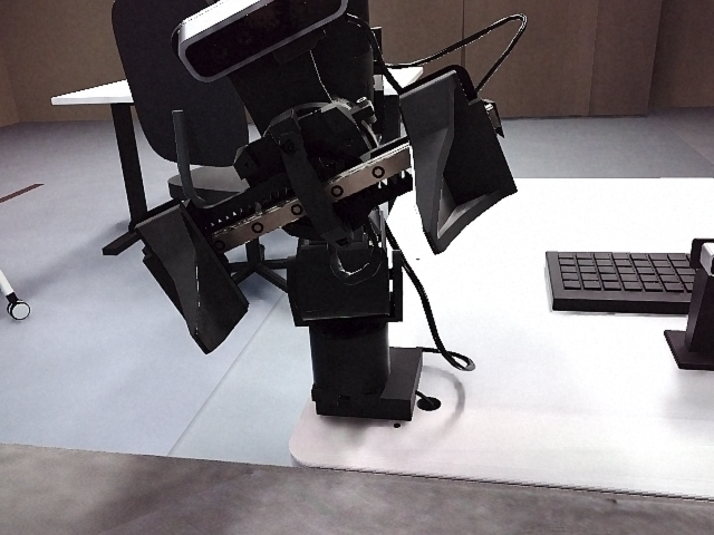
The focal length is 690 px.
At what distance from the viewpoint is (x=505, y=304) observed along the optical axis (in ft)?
2.280

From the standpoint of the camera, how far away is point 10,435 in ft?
6.175

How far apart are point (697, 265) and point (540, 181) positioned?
0.567 metres

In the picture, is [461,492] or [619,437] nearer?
[461,492]

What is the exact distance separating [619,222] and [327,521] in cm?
61.8

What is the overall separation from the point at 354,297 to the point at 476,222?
49.0 centimetres

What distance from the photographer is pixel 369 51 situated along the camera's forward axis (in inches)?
14.71

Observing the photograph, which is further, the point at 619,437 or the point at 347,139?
the point at 619,437

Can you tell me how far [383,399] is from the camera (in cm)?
52.3

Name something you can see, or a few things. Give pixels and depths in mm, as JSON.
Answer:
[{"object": "keyboard", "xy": [599, 272], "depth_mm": 714}]

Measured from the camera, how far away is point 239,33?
0.297 meters

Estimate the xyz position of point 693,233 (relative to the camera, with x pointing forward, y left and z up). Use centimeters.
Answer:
(84.2, -40.9, 4.1)

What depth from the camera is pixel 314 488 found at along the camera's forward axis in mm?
468

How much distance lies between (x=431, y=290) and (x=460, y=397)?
0.202 m

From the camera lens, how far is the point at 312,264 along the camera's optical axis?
0.467m

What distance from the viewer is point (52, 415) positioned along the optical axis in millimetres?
1965

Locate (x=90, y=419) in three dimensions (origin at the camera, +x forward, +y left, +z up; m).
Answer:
(1.933, 0.743, -0.425)

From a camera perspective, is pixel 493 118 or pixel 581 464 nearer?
pixel 493 118
